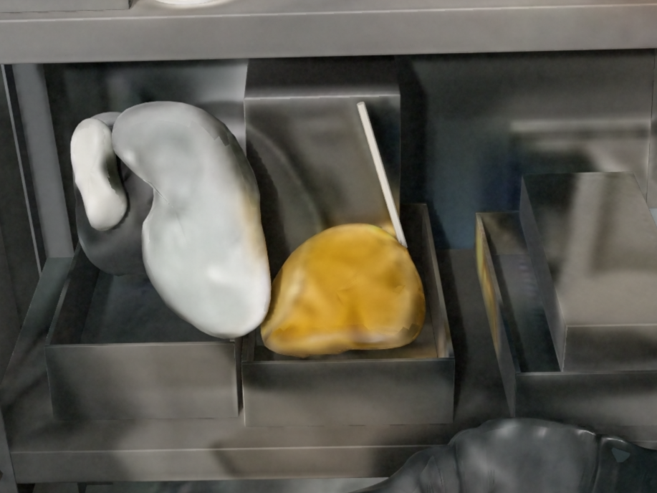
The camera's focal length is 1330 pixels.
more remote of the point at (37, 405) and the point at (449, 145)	point at (449, 145)
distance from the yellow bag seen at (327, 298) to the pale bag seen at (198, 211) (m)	0.12
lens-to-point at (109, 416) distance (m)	1.03
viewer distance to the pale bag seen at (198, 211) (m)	0.96
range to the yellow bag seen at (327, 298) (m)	1.00
